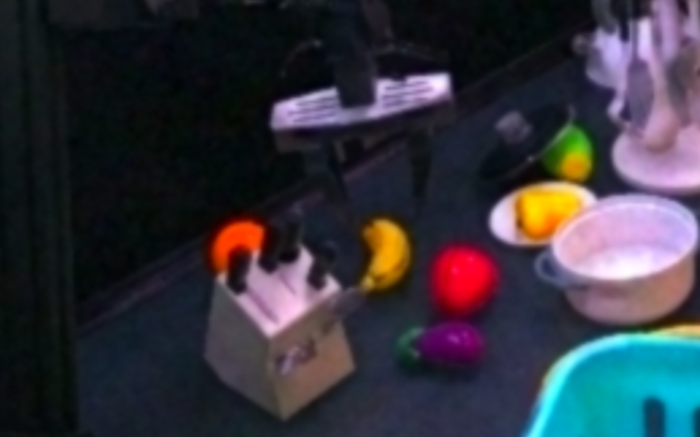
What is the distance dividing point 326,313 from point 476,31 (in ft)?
1.554

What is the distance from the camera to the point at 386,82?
1065mm

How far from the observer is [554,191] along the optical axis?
115.5 centimetres

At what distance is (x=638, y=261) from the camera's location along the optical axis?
104.4cm

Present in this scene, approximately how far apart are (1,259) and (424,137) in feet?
1.456

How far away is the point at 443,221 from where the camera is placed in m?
1.168

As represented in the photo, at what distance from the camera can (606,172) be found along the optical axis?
1.174 metres

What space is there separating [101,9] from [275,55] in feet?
1.754

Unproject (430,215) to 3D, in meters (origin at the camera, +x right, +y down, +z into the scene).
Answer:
(0.076, -0.002, 1.181)

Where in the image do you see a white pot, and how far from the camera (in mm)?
(622, 270), 1040 mm

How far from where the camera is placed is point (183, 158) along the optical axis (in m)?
1.169

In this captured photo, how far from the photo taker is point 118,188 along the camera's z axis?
3.744 ft

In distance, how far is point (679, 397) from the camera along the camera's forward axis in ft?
2.549

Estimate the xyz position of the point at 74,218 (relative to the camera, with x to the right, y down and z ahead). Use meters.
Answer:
(-0.242, 0.001, 1.127)

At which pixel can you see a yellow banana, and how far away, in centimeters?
(386, 264), 108.5 centimeters

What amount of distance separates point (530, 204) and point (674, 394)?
0.351 metres
